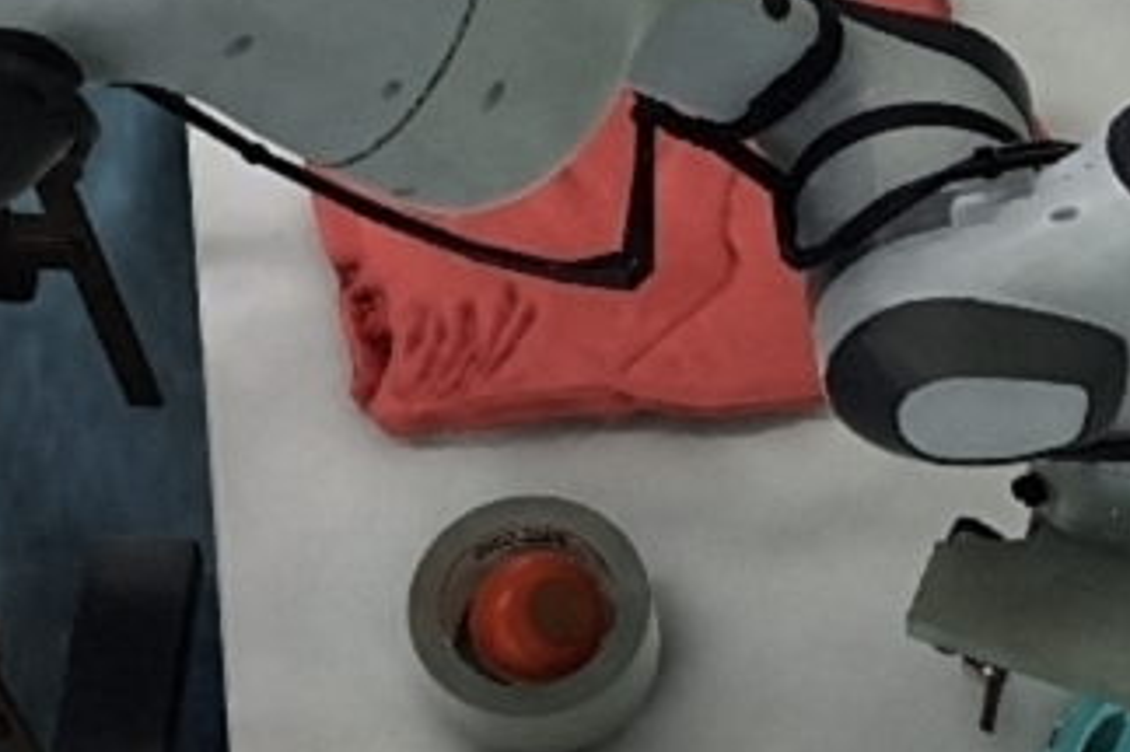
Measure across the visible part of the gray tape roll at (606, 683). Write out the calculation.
True span ≈ 11.2 cm
Edge pixels: (493, 500), (575, 747)
Span in pixels = √((575 - 493)² + (747 - 500)²) = 260 px
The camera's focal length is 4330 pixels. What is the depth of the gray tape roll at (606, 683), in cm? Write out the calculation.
Depth = focal length × true span / span in pixels = 4330 × 11.2 / 260 = 186.5 cm
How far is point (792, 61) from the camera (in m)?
1.600
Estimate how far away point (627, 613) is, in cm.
183.8
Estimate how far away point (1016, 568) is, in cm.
166.0
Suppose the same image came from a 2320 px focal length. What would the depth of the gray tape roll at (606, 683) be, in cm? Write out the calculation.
Depth = focal length × true span / span in pixels = 2320 × 11.2 / 260 = 99.9 cm
